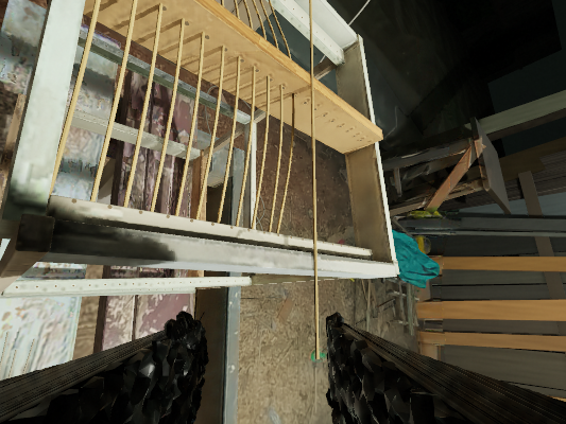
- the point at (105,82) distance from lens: 44.7 centimeters
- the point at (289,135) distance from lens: 171.6 centimeters
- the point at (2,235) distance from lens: 8.1 centimeters
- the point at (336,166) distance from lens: 198.7 centimeters
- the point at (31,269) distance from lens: 33.8 centimeters
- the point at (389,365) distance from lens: 3.7 centimeters
